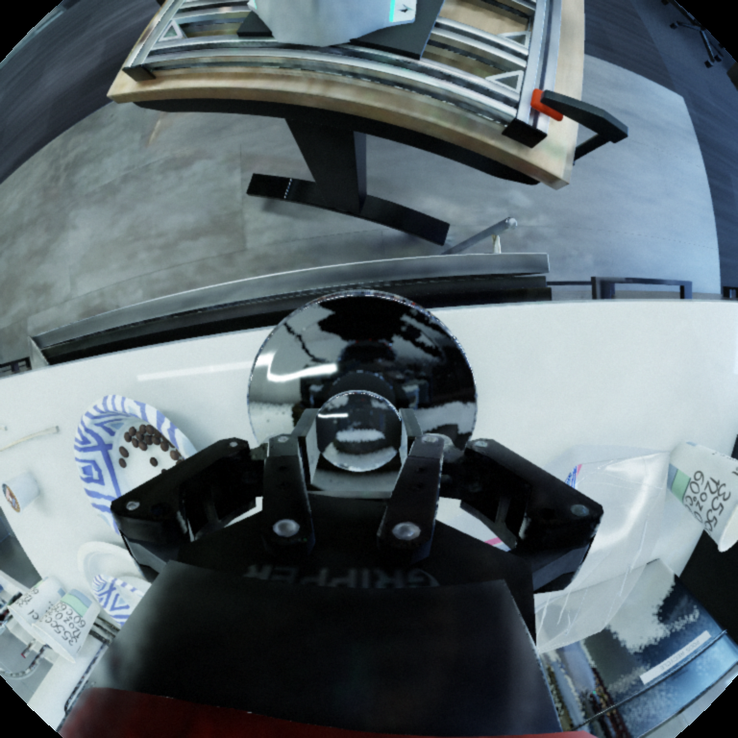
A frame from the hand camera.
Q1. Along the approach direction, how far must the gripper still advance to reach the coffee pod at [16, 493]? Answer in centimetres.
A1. 1.8 cm

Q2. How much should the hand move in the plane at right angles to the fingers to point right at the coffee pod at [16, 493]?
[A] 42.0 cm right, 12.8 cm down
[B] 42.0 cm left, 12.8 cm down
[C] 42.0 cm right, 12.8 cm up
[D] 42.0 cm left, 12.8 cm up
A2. [B]

